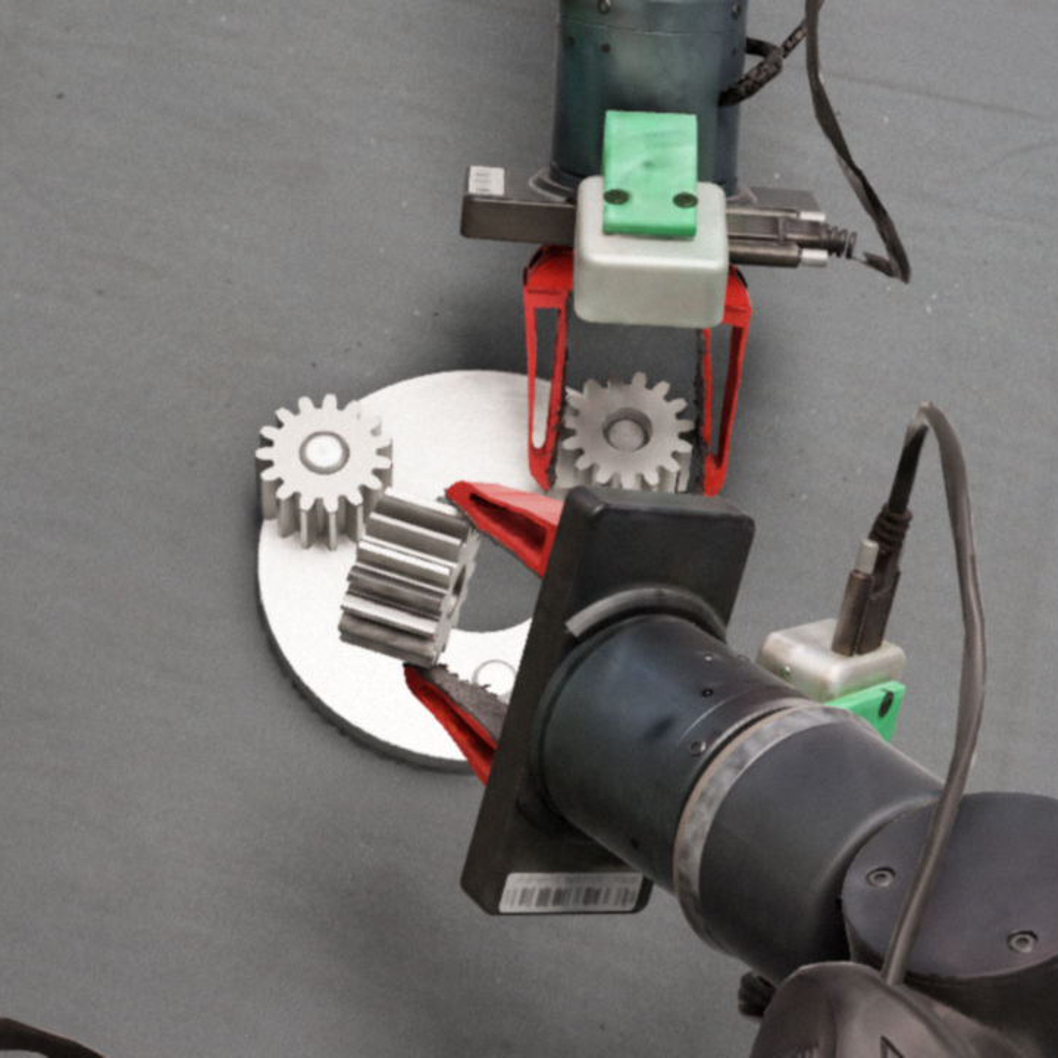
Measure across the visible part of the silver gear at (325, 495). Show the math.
True size ≈ 4.4 cm
Edges: (320, 408), (329, 550)
Size in pixels = √((329 − 320)² + (550 − 408)²) = 142 px
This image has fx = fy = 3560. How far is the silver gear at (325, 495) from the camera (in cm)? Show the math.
Distance from the camera = focal length × true size ÷ size in pixels = 3560 × 4.4 ÷ 142 = 110.3 cm
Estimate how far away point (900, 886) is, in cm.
74.9
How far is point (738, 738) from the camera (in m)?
0.806
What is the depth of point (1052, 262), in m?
1.183
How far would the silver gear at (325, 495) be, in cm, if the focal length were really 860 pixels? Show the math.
Distance from the camera = focal length × true size ÷ size in pixels = 860 × 4.4 ÷ 142 = 26.6 cm
